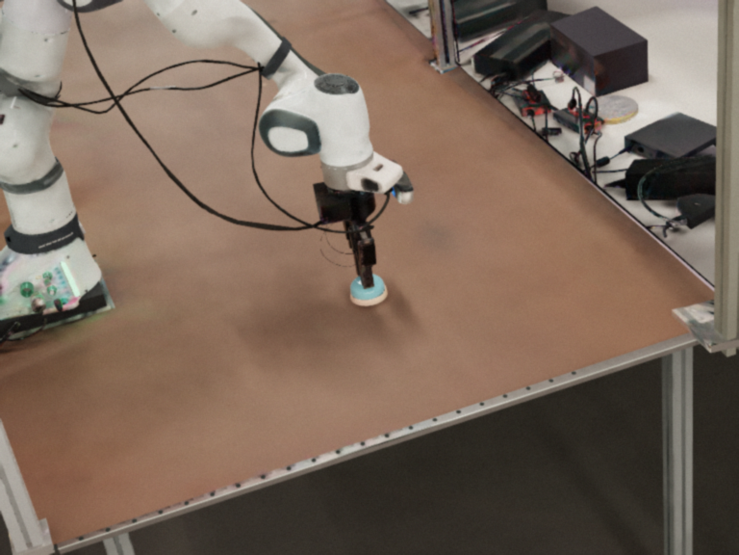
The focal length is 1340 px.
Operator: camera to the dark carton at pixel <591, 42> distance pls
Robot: approximately 2.86 meters
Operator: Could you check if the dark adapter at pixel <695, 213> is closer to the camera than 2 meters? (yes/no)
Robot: no
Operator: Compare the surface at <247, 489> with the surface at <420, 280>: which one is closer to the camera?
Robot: the surface at <247, 489>
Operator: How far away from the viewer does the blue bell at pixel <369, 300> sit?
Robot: approximately 2.31 meters
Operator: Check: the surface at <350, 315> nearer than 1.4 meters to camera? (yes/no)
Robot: no
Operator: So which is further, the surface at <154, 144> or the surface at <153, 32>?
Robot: the surface at <153, 32>
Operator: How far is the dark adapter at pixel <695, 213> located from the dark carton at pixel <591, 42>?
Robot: approximately 0.63 meters
